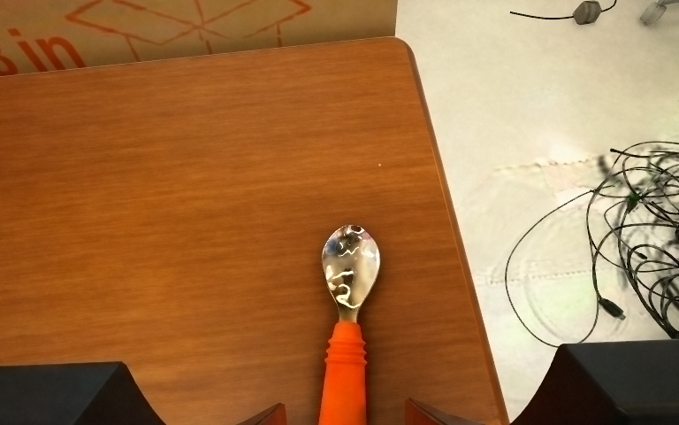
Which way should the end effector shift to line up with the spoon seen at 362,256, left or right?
right
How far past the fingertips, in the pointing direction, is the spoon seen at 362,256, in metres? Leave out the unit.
0.059
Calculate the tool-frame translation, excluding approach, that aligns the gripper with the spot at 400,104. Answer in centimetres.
right by 3.8 / up by 10.0
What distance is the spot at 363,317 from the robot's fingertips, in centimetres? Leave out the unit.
4.8
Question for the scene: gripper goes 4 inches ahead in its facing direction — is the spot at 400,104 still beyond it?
Yes
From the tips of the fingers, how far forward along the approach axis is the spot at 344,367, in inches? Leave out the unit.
1.0
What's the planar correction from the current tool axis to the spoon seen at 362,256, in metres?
right by 0.011 / up by 0.035
